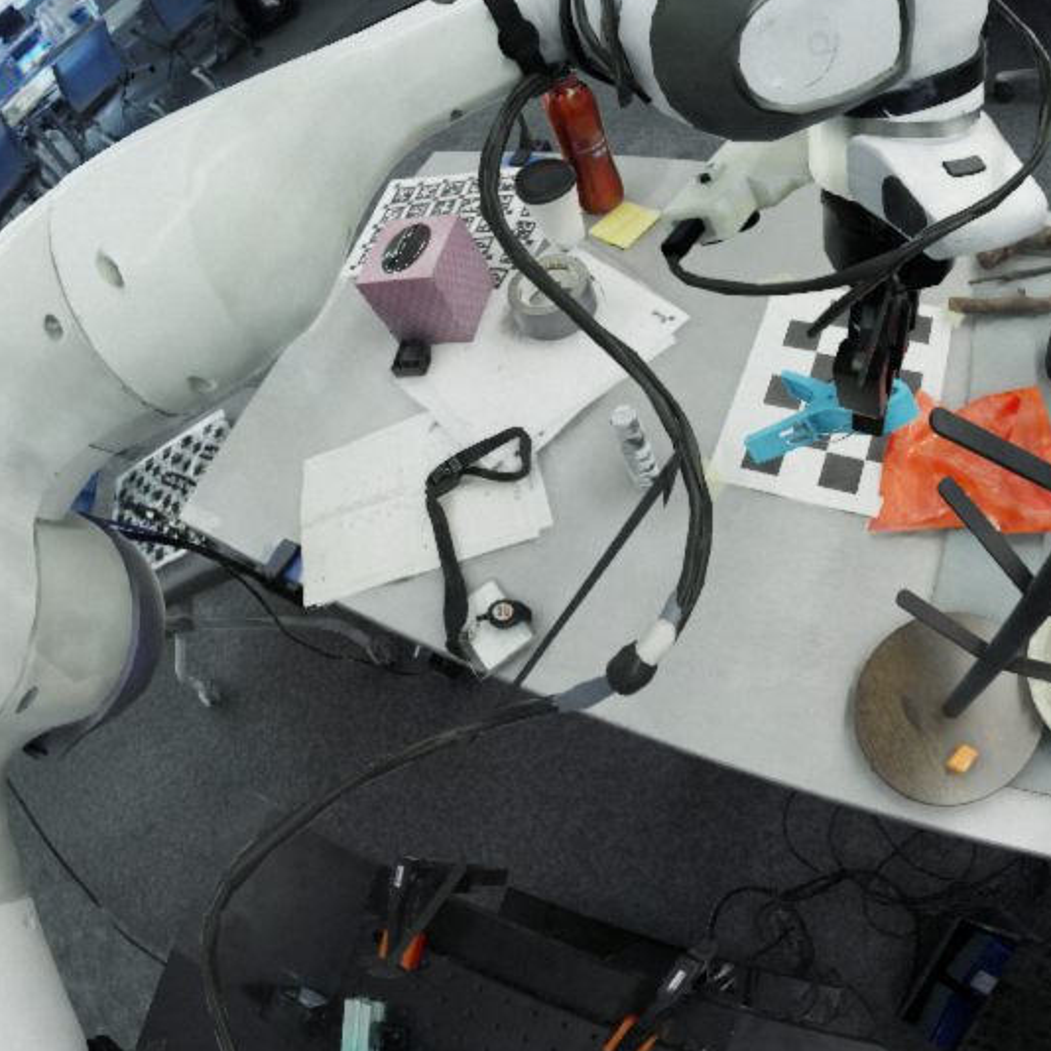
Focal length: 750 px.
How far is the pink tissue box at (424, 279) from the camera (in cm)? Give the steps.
True size: about 15.3 cm
Endpoints: (421, 216), (428, 336)
Size in the image = sqrt((428 - 421)^2 + (336 - 216)^2) = 120 px
Distance from the camera = focal length * true size / size in the image = 750 * 15.3 / 120 = 95.6 cm
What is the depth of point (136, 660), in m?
0.28
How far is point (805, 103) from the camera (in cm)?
24.3
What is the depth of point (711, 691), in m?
0.63
